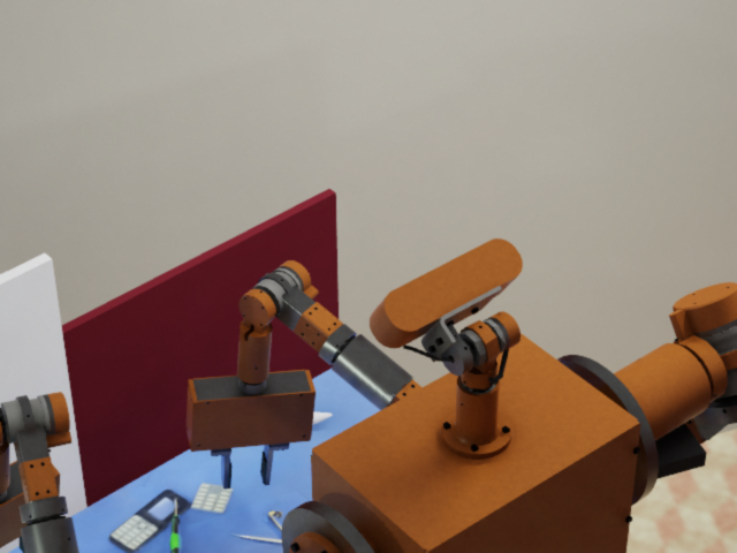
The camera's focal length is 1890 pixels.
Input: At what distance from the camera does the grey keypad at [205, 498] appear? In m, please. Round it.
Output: 2.6 m
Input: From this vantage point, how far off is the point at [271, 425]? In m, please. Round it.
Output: 2.4 m
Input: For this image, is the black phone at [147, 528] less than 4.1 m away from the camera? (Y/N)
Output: Y
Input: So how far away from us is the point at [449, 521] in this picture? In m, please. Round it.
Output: 1.7 m
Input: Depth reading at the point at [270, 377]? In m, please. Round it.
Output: 2.4 m
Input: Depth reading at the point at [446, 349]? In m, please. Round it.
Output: 1.7 m
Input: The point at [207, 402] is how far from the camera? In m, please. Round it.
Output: 2.4 m
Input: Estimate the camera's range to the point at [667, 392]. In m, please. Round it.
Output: 1.9 m
